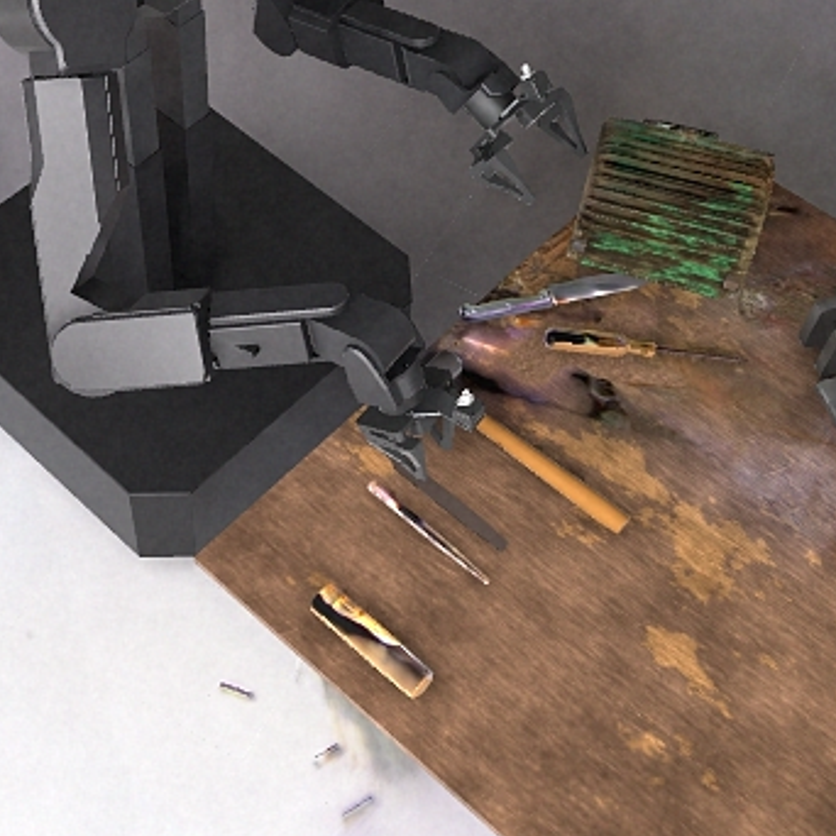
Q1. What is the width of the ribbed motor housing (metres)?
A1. 0.21 m

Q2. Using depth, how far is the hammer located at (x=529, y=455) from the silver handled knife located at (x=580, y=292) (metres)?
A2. 0.26 m

